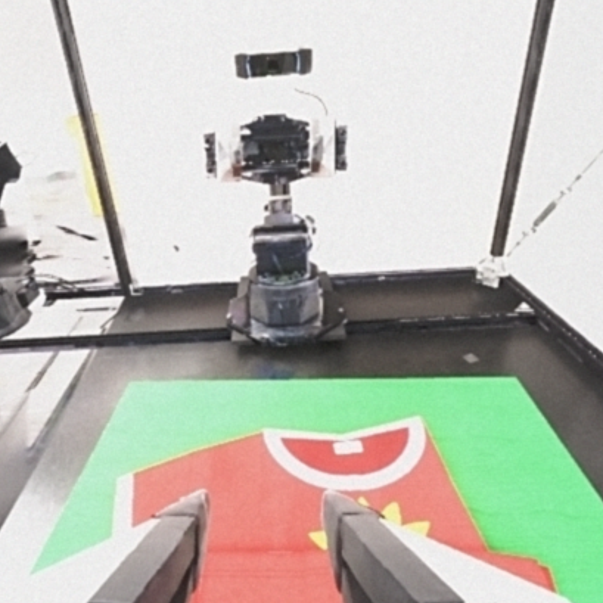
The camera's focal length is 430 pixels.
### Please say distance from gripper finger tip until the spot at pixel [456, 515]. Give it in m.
~0.272 m.

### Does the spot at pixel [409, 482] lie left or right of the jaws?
Right.

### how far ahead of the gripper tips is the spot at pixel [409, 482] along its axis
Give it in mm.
~211 mm.

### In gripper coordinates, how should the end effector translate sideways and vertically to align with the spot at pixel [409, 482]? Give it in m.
0.128 m to the right; 0.130 m down.

